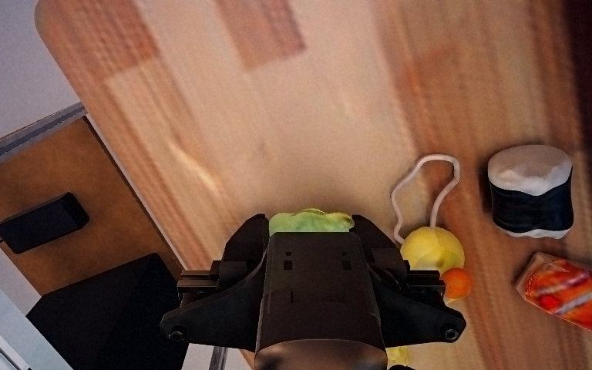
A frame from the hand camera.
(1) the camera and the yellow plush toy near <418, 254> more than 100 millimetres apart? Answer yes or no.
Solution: yes
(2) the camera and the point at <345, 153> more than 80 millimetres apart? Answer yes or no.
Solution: yes
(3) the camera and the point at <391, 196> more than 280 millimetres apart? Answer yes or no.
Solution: no
